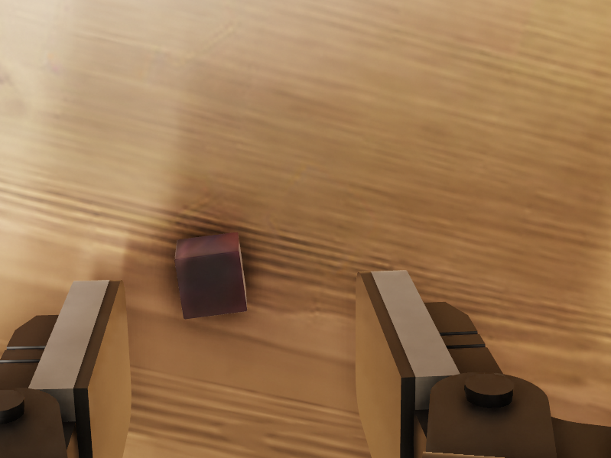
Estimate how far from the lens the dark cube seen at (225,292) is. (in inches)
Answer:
7.2 inches
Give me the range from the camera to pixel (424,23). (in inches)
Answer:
7.2 inches
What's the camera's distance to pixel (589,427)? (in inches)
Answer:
4.7 inches
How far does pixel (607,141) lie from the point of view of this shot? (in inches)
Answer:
7.6 inches
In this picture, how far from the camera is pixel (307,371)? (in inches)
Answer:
7.9 inches
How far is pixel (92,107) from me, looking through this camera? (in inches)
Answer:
7.2 inches
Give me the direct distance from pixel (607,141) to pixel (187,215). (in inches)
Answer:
2.9 inches
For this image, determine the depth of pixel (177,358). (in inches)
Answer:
7.8 inches
